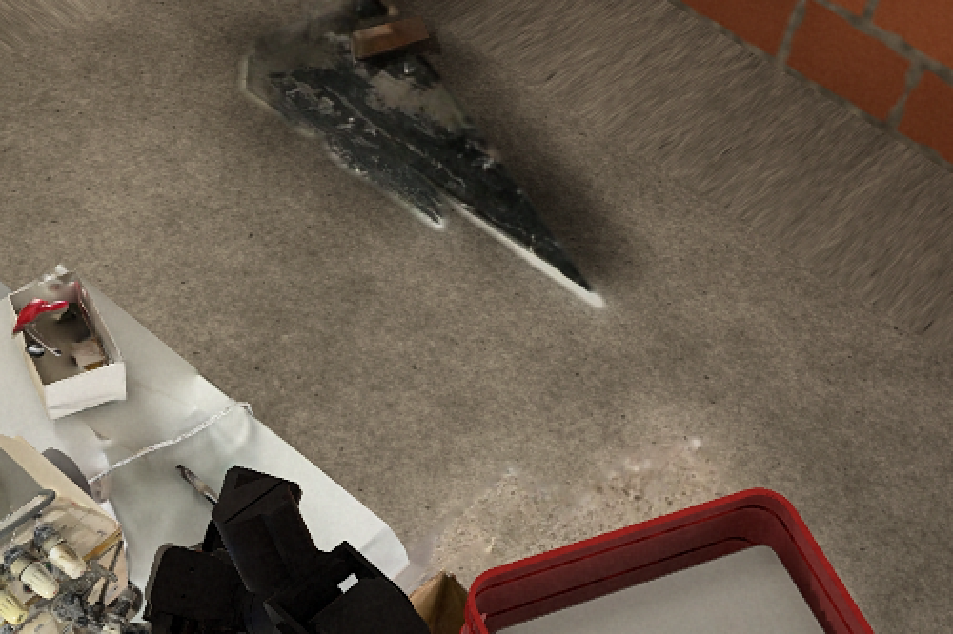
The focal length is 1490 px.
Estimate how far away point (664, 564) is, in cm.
151.5
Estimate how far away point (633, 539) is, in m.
1.437
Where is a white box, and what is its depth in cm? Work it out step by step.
Pixel: (82, 374)
Edge pixels: (39, 283), (94, 409)
Span in the image = sqrt((94 - 39)**2 + (409 - 283)**2) = 137 px
Actual span ~ 14.6 cm
Distance from the camera = focal length * actual span / span in the image = 1490 * 14.6 / 137 = 158.8 cm
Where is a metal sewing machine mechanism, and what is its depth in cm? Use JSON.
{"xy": [101, 625], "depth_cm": 119.3}
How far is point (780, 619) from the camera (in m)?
1.413
